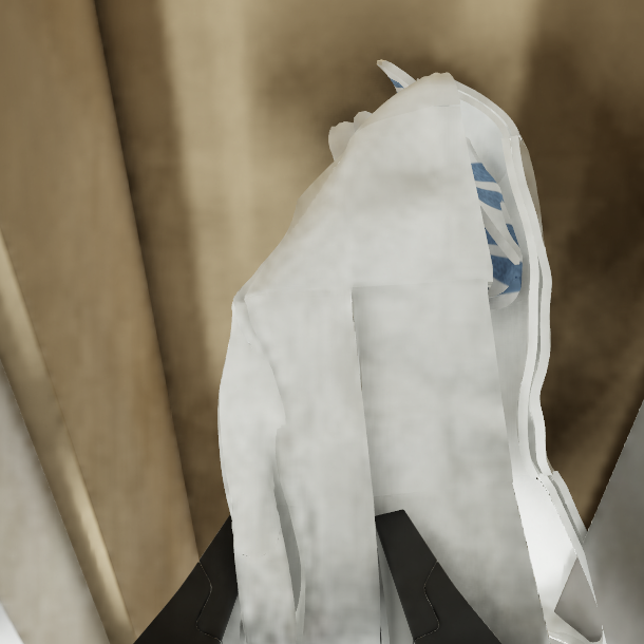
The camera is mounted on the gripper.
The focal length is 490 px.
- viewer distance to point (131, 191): 23 centimeters
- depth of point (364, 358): 12 centimeters
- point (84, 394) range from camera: 15 centimeters
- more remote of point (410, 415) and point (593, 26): point (593, 26)
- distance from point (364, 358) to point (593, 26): 21 centimeters
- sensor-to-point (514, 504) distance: 12 centimeters
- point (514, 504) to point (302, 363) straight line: 7 centimeters
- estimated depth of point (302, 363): 11 centimeters
